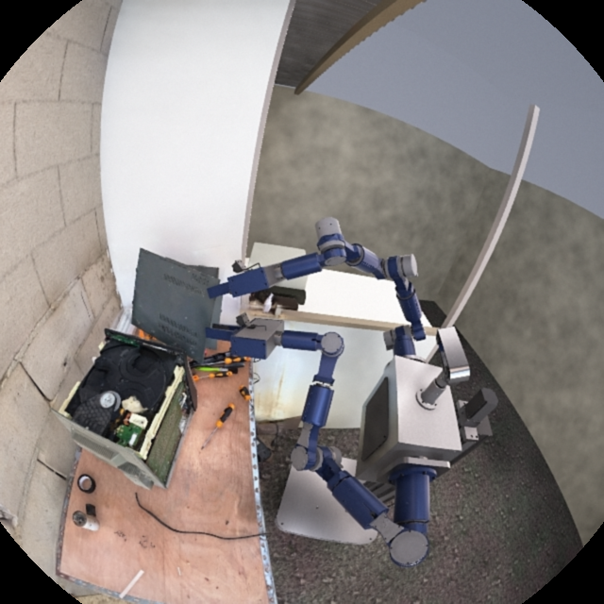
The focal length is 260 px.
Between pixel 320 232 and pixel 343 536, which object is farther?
pixel 343 536

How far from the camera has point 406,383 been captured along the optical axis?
1.998 ft

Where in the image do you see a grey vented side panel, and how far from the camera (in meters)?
[192,307], 0.633 meters

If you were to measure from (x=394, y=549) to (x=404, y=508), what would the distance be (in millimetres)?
113

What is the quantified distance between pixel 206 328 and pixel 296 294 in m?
0.74

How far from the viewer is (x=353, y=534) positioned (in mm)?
925

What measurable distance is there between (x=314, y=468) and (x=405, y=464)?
20.7cm

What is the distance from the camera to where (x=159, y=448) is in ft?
1.66

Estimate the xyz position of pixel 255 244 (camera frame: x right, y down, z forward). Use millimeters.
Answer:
(-280, -342, 1499)

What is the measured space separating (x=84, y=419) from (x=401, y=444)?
0.71 m

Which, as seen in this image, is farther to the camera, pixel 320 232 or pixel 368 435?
pixel 368 435

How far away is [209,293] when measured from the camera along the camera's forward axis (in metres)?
0.60

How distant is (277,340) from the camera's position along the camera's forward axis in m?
0.59

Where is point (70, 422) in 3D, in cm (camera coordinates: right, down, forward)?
(-51.2, 26.6, 35.9)

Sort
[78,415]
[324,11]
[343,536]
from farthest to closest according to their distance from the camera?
[343,536] → [324,11] → [78,415]

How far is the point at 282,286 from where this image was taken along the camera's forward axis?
1365 millimetres

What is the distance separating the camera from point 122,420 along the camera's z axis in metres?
0.44

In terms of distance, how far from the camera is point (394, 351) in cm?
84.7
